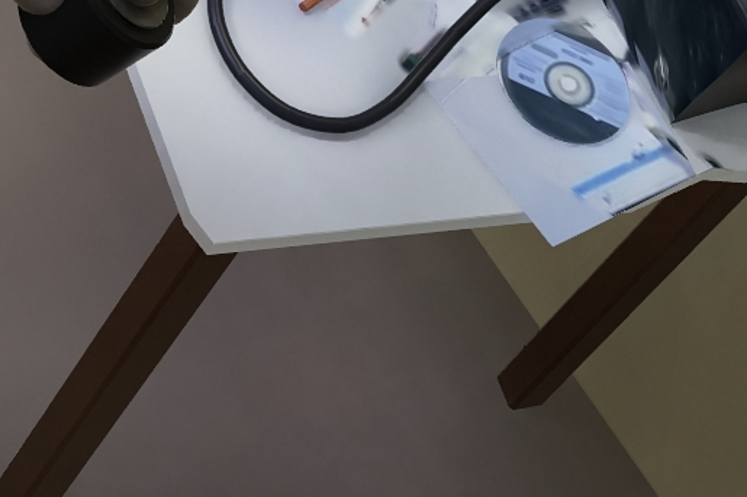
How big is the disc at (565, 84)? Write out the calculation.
Physical size ≈ 12.1 cm
Edges: (510, 29), (614, 133)
Size in pixels = sqrt((614 - 510)^2 + (133 - 29)^2) = 147 px
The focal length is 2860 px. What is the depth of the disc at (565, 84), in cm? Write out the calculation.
Depth = focal length * physical size / size in pixels = 2860 * 12.1 / 147 = 235.4 cm
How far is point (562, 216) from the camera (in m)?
2.272
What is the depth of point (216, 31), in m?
2.230
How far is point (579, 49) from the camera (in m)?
2.367
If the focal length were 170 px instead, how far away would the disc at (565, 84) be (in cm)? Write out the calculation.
Depth = focal length * physical size / size in pixels = 170 * 12.1 / 147 = 14.0 cm
